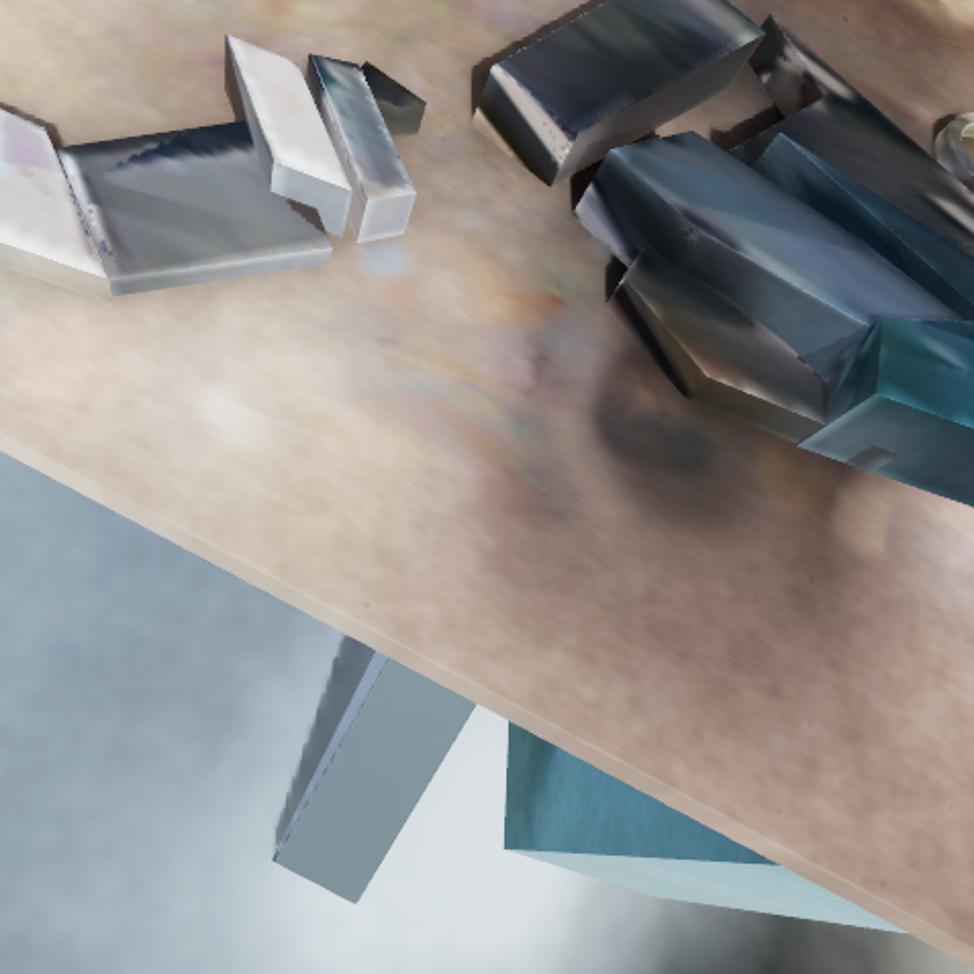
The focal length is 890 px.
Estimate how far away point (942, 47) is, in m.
0.39
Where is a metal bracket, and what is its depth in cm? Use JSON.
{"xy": [301, 131], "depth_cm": 27.4}
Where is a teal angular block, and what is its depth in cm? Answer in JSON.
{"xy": [952, 417], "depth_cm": 26.6}
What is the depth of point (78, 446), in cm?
25.1
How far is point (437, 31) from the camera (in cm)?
33.2
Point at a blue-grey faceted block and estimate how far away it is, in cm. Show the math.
Location: (644, 201)
Edge pixels: (603, 161), (863, 331)
Size in the image = √((863 − 603)² + (331 − 161)²) = 311 px
True size ≈ 9.9 cm
Distance = focal length × true size ÷ size in the image = 890 × 9.9 ÷ 311 = 28.3 cm
